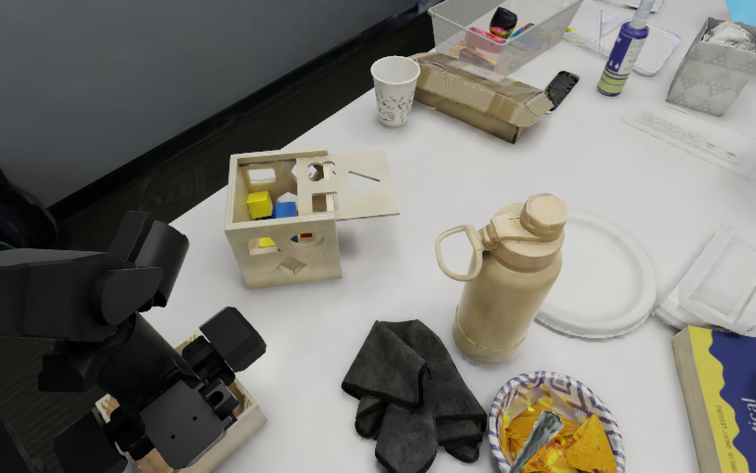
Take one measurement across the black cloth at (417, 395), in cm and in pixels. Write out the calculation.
Actual span ≈ 14.3 cm
Edge pixels: (357, 433), (458, 371)
Span in the image = sqrt((458 - 357)^2 + (433 - 371)^2) = 119 px
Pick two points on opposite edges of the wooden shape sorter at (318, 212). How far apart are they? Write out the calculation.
Actual span ≈ 22.3 cm
Edge pixels: (224, 224), (397, 203)
Span in the image = sqrt((397 - 224)^2 + (224 - 203)^2) = 174 px
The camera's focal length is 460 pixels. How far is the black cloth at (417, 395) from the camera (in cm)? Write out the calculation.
Distance from the camera = focal length * actual span / span in the image = 460 * 14.3 / 119 = 55.3 cm
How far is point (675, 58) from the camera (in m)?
1.064
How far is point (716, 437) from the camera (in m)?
0.512
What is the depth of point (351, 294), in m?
0.678
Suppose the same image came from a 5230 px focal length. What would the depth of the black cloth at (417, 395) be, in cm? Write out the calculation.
Distance from the camera = focal length * actual span / span in the image = 5230 * 14.3 / 119 = 628.5 cm
